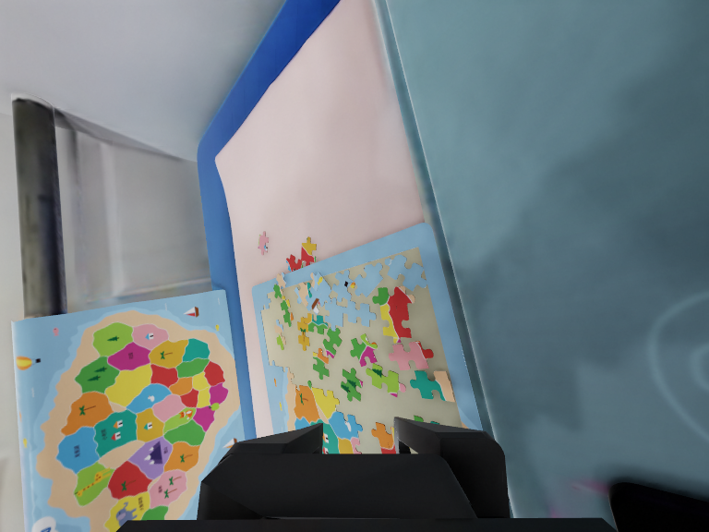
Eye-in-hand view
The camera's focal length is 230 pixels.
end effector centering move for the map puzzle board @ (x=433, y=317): right: 2.2 inches and up: 2.6 inches
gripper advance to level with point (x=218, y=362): 11.6 inches
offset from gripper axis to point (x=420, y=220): right: 1.9 inches and up: 5.5 inches
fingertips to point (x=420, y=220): 5.9 inches
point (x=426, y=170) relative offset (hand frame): right: 2.0 inches, up: 6.9 inches and forward: 0.2 inches
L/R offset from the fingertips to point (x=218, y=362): left: 10.0 inches
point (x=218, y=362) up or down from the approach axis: down
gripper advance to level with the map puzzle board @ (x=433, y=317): 1.0 inches
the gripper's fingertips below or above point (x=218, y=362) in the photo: below
